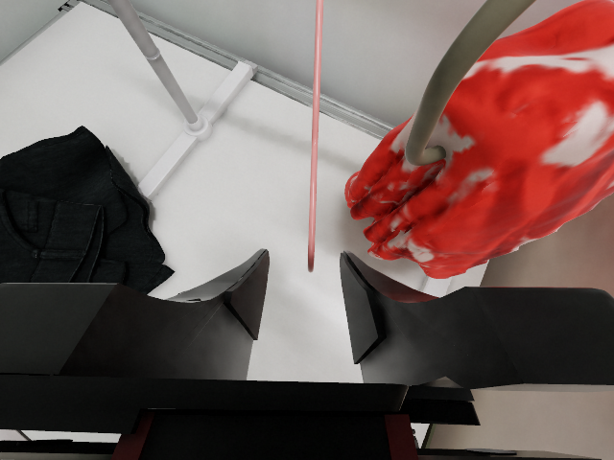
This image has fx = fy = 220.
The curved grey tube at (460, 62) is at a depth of 5.3 cm.
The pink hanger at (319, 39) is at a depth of 10.4 cm.
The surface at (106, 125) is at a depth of 46.8 cm.
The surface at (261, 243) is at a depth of 39.5 cm.
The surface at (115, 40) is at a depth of 53.6 cm.
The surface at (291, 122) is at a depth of 46.6 cm.
